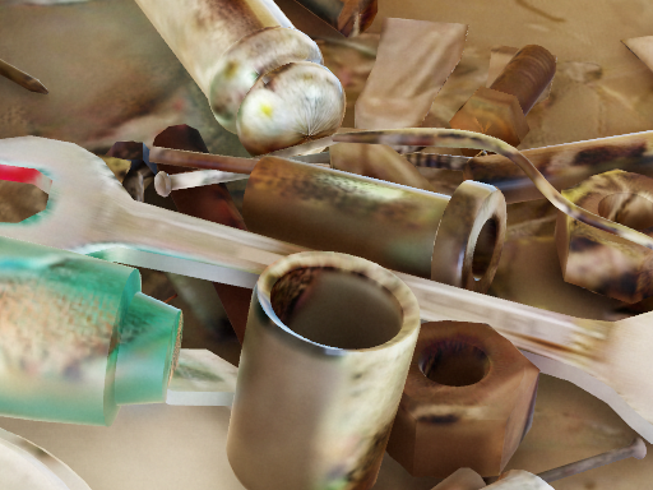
**Question:** For this image, determine the depth of the short hollow cylinder located at (299, 326).
**Answer:** 41.1 cm

**Question:** Estimate the real-world distance between the short hollow cylinder located at (299, 326) and the flat pinkish-tan scrap located at (402, 54).
**Answer:** 12.7 cm

**Question:** Determine whether the flat pinkish-tan scrap located at (402, 54) is positioned farther from the camera than the point at (510, 387).
**Answer:** Yep

**Question:** Using depth, how far is the point at (510, 387) from the point at (642, 282)?
**Answer:** 5.6 cm

**Question:** Length of the straight line joining the point at (15, 157) and the point at (316, 193)?
**Answer:** 5.9 cm

**Question:** Which object has the greater depth, the point at (190, 468) or the point at (438, 66)?
**Answer:** The point at (438, 66)

**Question:** Can you tell how far the point at (316, 193) is from the camera?
**Answer:** 45.7 cm

